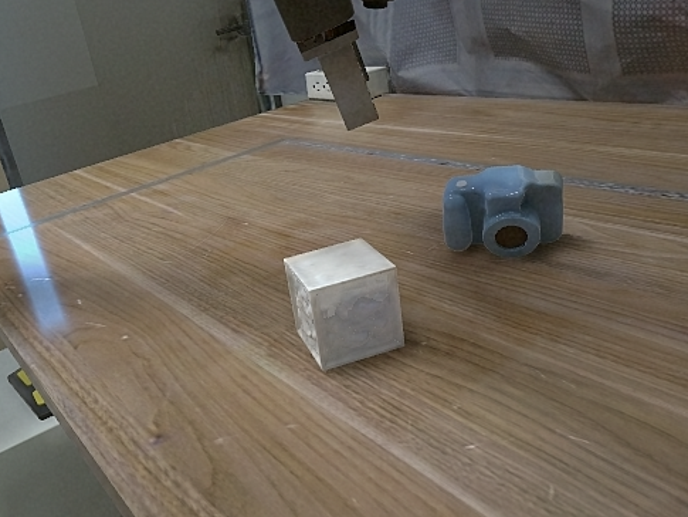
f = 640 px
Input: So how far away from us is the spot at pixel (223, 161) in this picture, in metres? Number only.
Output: 0.860
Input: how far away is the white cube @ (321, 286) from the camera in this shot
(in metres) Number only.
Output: 0.353
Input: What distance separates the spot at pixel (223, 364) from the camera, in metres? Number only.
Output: 0.390
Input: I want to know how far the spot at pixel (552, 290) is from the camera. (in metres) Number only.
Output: 0.425
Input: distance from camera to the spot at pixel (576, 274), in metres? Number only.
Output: 0.440
